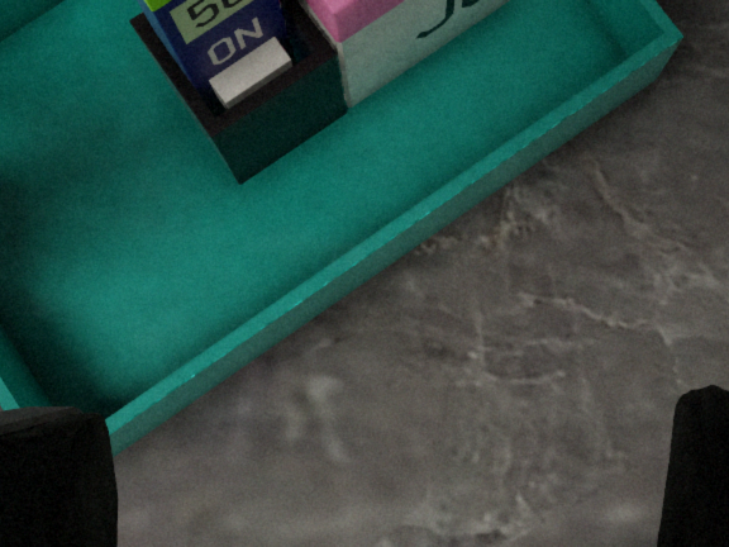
<question>Determine whether the point at column 10, row 358 is located at a distance greater than 4.6 inches from the camera.</question>
<answer>Yep.</answer>
<question>Determine whether the point at column 625, row 195 is located at a distance greater than 20 inches from the camera.</question>
<answer>Nope.</answer>
<question>Determine whether the point at column 443, row 210 is located at a distance greater than 6 inches from the camera.</question>
<answer>Yep.</answer>
<question>Determine whether the point at column 214, row 528 is located at a distance greater than 20 inches from the camera.</question>
<answer>Nope.</answer>
<question>Determine whether the point at column 697, row 158 is located at a distance greater than 4.3 inches from the camera.</question>
<answer>Yep.</answer>
